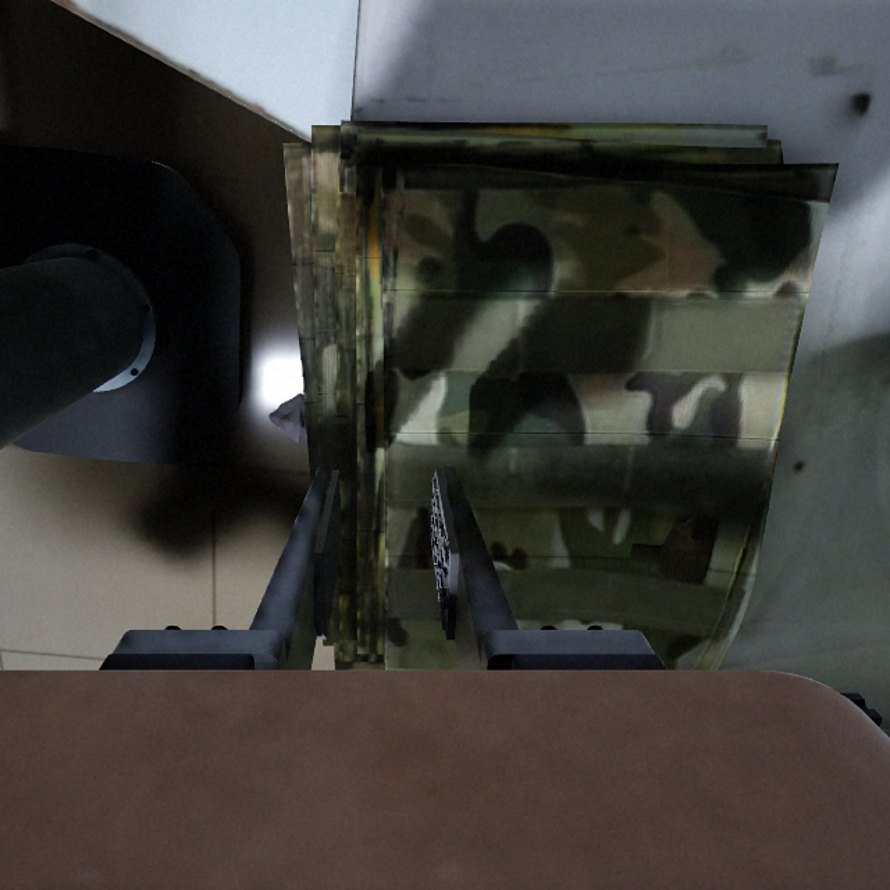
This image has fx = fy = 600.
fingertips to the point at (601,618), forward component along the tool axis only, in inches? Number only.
1.1
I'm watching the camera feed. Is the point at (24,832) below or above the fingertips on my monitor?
below
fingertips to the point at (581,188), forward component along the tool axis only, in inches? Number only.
0.9
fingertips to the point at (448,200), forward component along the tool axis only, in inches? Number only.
1.0
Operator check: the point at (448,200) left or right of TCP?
right
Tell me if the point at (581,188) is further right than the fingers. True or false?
true
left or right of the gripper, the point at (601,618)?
right
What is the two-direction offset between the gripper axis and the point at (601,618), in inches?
3.3 right, 2.5 down
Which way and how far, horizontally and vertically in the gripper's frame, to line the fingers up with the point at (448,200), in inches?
0.7 right, 3.5 up
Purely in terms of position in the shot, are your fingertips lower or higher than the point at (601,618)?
higher
